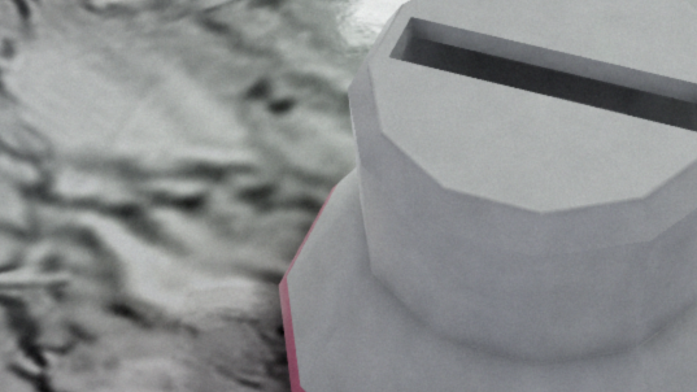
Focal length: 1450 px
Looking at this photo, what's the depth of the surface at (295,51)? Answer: 23.0 centimeters
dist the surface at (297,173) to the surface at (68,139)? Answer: 3.6 centimeters
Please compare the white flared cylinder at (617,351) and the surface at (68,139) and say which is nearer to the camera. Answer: the white flared cylinder at (617,351)
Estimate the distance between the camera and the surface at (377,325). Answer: 17.2 centimeters
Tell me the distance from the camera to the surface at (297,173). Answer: 21.3 centimeters
